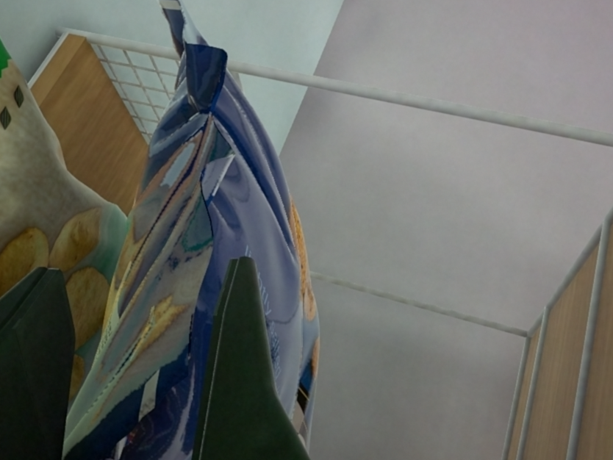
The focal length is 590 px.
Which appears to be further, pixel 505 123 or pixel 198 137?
pixel 505 123

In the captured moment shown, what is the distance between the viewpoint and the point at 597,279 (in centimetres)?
22.9

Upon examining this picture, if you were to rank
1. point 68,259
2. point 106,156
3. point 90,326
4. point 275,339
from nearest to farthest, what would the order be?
point 275,339 → point 68,259 → point 90,326 → point 106,156

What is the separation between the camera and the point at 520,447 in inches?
11.53

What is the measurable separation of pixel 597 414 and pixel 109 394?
16.8 cm

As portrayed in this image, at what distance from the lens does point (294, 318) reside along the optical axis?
150 millimetres

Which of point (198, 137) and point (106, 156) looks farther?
point (106, 156)

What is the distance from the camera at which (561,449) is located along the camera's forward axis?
0.729 feet

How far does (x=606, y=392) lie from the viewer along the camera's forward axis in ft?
0.612

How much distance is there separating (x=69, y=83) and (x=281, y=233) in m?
0.151

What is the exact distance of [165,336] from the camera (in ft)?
0.231

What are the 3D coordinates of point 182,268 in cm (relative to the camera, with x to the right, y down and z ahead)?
(-1.7, 0.5, 8.2)

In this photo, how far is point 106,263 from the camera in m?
0.215

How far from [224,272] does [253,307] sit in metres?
0.044

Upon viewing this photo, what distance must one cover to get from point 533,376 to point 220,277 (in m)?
0.252

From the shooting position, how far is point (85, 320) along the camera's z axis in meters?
0.213

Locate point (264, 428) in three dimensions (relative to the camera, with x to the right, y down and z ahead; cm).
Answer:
(-0.3, 1.6, 4.9)

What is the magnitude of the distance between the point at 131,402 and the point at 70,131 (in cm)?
21.8

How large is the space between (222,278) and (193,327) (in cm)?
1.3

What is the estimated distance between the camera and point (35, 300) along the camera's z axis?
69 mm

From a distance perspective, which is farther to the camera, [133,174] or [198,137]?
[133,174]

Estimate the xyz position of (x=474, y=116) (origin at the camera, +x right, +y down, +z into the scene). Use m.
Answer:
(0.060, -0.041, 0.214)

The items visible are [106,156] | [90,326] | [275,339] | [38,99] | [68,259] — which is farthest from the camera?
[106,156]
